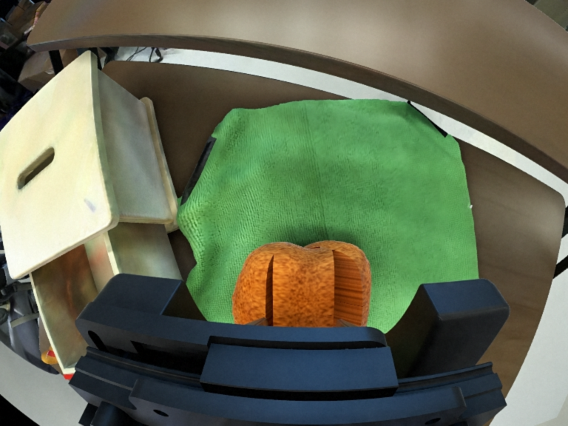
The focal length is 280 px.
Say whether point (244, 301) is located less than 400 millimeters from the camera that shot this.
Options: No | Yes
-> Yes
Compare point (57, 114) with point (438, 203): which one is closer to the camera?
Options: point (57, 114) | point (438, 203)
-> point (57, 114)
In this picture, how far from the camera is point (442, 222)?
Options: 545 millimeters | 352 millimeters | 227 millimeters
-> 227 millimeters
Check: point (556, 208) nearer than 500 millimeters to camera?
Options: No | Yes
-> Yes
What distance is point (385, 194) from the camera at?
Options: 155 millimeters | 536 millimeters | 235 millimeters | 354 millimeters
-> 235 millimeters
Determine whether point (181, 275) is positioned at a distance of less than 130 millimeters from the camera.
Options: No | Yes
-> No
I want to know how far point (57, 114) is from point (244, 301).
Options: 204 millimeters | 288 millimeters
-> 204 millimeters
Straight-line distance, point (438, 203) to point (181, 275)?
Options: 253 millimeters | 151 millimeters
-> 253 millimeters
